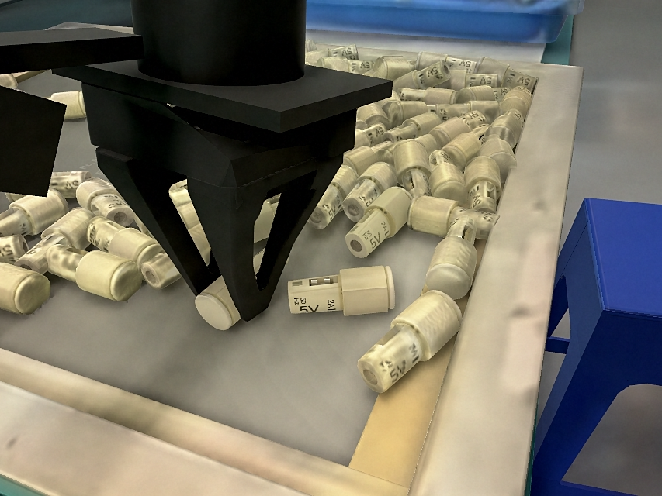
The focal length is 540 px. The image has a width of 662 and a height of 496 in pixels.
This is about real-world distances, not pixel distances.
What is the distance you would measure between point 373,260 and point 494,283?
6.4 cm

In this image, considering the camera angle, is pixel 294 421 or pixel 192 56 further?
pixel 294 421

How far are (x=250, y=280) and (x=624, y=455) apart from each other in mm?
971

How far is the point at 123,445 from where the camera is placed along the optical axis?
17.3 centimetres

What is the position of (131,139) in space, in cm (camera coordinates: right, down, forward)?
(-6.8, -3.7, 18.7)

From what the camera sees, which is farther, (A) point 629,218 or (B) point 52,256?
(A) point 629,218

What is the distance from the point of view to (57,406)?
7.35 inches

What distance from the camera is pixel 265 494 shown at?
15.6 cm

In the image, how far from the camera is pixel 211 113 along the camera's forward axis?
158 mm

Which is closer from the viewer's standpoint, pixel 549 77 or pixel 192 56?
pixel 192 56

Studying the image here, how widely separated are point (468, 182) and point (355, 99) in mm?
126

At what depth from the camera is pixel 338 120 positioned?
19.2cm

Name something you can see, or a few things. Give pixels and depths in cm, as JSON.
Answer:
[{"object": "cream plastic component", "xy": [214, 296], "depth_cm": 22.3}]

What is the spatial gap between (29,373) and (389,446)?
142 millimetres

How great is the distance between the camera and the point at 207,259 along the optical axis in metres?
0.261

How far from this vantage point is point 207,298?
0.222 metres

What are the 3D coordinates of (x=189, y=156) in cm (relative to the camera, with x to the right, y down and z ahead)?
(-4.5, -2.9, 17.4)

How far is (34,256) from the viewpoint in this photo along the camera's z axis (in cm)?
25.5
